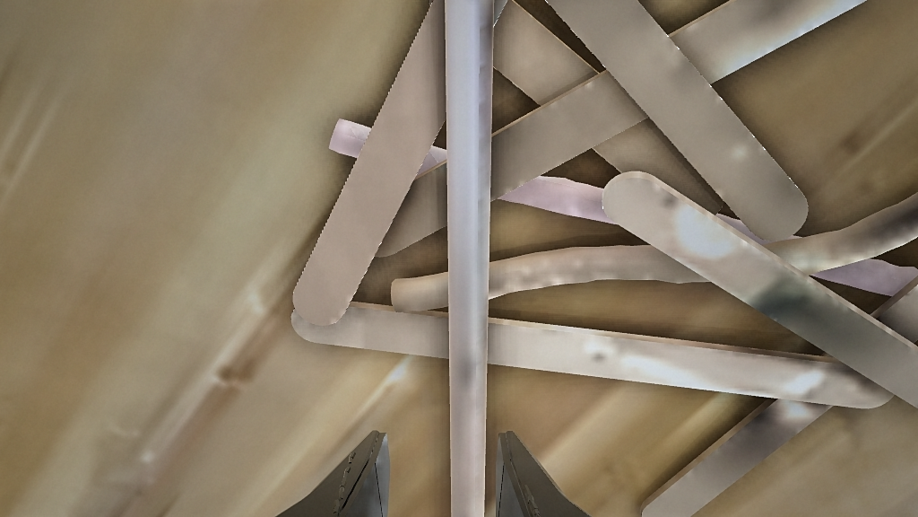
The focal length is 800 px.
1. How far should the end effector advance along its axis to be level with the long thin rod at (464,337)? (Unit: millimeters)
11mm.
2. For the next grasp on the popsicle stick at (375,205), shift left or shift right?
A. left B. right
A
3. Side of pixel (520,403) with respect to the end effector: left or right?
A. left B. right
B
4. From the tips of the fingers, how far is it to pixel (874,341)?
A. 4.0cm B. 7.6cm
B
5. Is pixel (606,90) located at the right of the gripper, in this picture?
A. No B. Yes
B
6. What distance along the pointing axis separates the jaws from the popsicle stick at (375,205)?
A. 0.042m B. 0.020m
B
